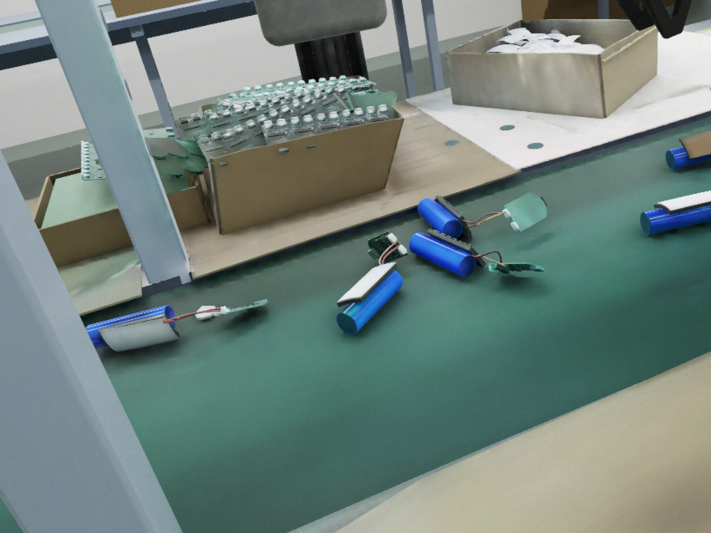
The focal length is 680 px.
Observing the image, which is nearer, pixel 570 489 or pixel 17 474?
pixel 17 474

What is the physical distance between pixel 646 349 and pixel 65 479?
1.146 ft

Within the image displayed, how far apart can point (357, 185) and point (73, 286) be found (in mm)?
286

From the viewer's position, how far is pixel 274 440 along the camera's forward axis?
0.439 metres

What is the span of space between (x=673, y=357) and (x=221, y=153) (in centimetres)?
44.9

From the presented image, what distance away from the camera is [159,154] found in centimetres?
69.8

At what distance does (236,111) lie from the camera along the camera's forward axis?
716mm

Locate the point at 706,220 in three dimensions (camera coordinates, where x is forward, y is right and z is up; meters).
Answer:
(0.549, 0.297, 0.039)

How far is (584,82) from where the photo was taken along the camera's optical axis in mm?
762

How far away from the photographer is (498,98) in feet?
2.813

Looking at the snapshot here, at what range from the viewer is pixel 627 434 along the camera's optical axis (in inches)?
14.27

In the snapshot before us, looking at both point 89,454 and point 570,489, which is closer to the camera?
point 89,454

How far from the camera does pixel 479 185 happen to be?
680 millimetres

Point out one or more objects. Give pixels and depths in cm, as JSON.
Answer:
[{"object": "cardboard box", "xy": [344, 175], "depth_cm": 69.4}, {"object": "brown cardboard sheet", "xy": [208, 250], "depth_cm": 66.8}]

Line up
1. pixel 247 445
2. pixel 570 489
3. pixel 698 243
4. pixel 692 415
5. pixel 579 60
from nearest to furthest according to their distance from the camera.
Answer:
pixel 570 489, pixel 692 415, pixel 247 445, pixel 698 243, pixel 579 60

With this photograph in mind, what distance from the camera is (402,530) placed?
1.124 ft

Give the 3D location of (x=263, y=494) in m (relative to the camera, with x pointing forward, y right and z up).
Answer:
(0.402, -0.052, -0.132)

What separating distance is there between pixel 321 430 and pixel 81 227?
376 millimetres
